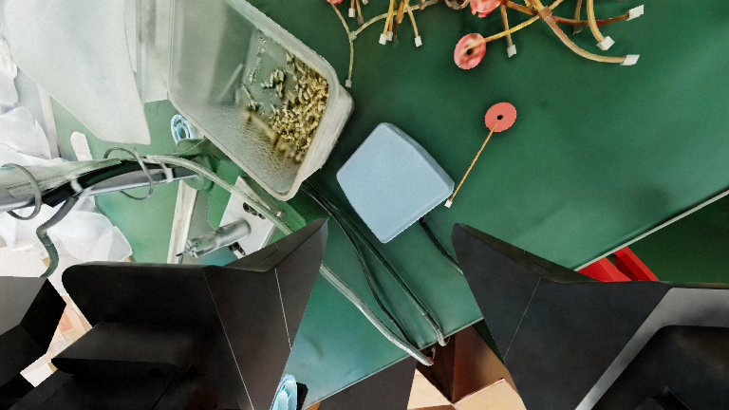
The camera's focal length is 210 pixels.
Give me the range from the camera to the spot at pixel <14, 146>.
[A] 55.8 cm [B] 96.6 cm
A

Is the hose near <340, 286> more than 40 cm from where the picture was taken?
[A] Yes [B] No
B

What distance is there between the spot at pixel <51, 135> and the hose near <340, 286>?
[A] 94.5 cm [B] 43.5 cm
A

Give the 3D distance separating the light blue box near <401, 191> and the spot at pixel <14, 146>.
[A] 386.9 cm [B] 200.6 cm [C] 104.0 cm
C

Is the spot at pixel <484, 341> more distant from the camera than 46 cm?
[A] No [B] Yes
B

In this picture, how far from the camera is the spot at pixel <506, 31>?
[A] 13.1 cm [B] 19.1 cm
A

